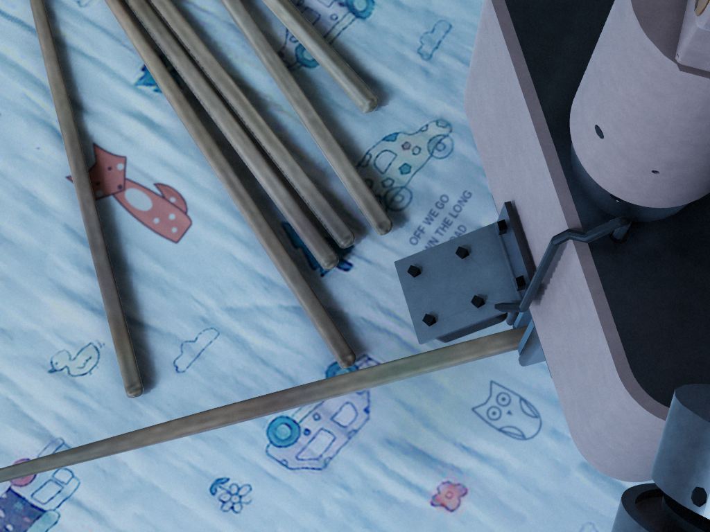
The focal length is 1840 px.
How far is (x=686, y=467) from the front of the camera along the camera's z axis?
36.9 centimetres

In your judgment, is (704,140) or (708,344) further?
(708,344)

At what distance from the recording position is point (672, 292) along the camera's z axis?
1.563 ft

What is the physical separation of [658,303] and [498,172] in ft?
0.296

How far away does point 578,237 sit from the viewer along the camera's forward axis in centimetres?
47.6

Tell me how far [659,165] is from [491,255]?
4.83 inches

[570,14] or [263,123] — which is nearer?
[570,14]

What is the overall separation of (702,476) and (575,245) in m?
0.124

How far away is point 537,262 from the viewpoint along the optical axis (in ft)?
1.733

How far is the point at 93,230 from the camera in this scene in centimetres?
71.6

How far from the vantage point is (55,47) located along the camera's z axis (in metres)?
0.743

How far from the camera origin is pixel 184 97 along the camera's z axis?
0.738 m

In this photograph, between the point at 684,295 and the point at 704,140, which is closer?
the point at 704,140

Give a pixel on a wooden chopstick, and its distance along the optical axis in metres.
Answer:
(368, 375), 0.634 metres

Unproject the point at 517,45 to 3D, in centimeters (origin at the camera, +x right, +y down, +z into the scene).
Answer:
(4.4, -6.0, 49.6)

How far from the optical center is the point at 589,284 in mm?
476

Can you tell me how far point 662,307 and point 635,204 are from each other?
2.8cm

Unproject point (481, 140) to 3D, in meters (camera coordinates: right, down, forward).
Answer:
(0.039, -0.039, 0.562)
